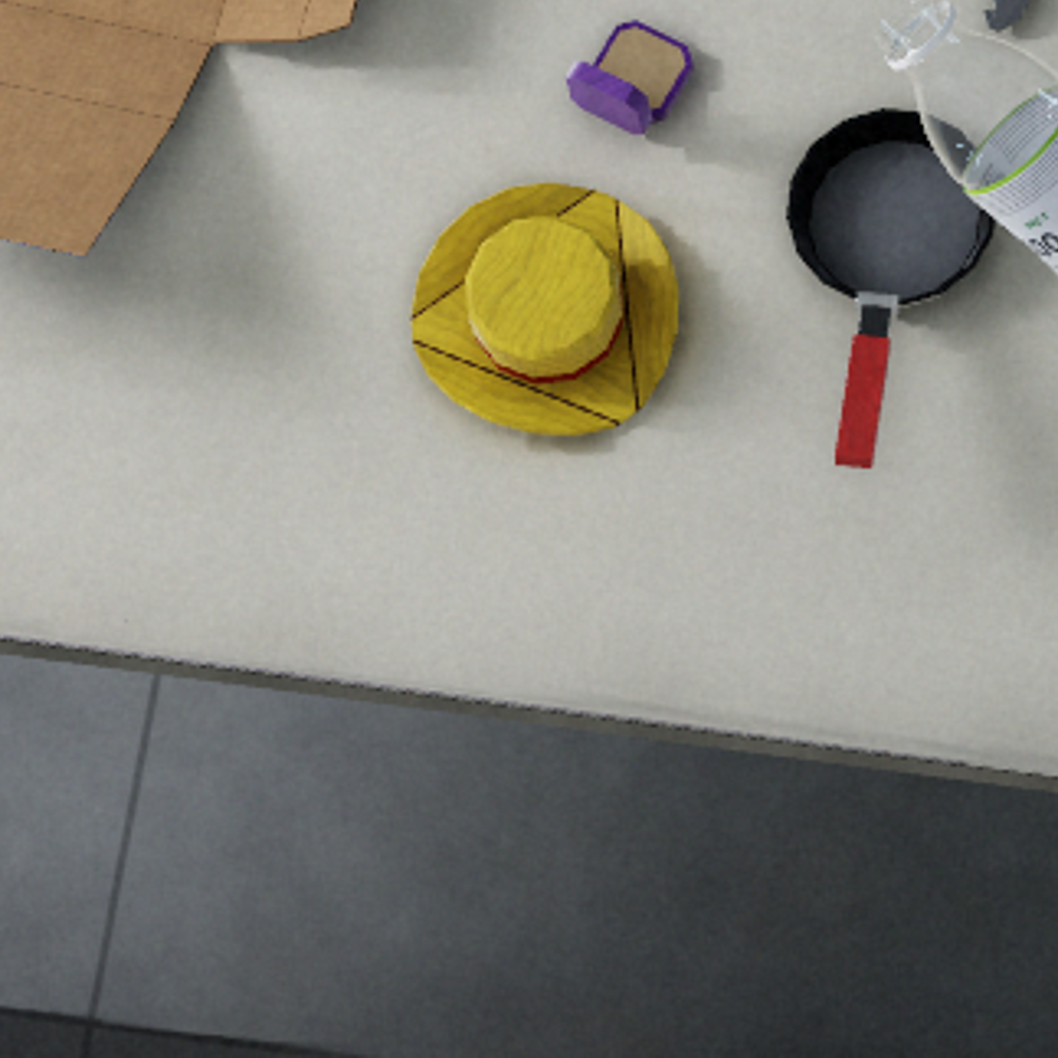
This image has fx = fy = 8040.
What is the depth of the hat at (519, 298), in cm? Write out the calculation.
Real span ≈ 13.3 cm
Edge pixels: (419, 270), (674, 343)
Apparent span = √((674 - 419)² + (343 - 270)²) = 265 px
Depth = focal length × real span / apparent span = 8040 × 13.3 / 265 = 403.5 cm
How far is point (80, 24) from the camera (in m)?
4.007
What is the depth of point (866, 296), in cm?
389.1
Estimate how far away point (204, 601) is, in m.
3.898
